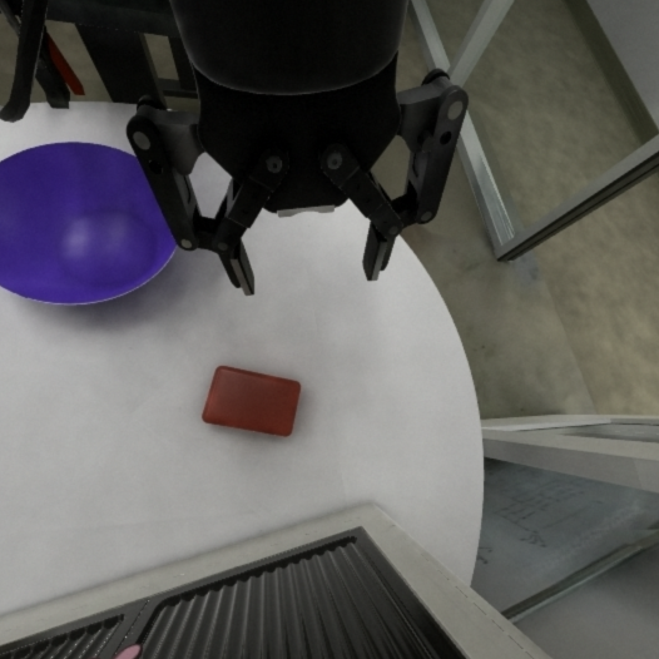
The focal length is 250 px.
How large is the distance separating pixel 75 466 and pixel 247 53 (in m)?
0.364

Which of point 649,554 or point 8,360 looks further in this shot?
point 649,554

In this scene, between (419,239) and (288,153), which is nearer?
(288,153)

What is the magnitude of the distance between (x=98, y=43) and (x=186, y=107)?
1255mm

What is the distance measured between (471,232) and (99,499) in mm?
1839

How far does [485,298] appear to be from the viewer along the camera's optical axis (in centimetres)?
143.1

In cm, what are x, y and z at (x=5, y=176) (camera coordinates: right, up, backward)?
(-35.1, 16.0, -27.3)

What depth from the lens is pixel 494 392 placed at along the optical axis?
1252 mm

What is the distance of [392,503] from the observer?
0.296 metres

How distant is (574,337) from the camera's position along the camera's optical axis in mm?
1492

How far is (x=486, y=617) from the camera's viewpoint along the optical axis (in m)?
0.126

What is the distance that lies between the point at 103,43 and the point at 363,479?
0.723 metres

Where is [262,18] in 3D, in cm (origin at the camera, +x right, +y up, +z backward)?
(-1.7, 7.5, -7.1)

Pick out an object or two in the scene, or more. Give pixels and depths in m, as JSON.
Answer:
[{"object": "red rounded rectangular block", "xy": [228, 389], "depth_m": 0.263}, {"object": "purple dish", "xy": [85, 244], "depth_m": 0.310}]

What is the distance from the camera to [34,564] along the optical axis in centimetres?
20.0

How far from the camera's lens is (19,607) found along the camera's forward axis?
0.187m

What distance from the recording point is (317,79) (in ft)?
0.266
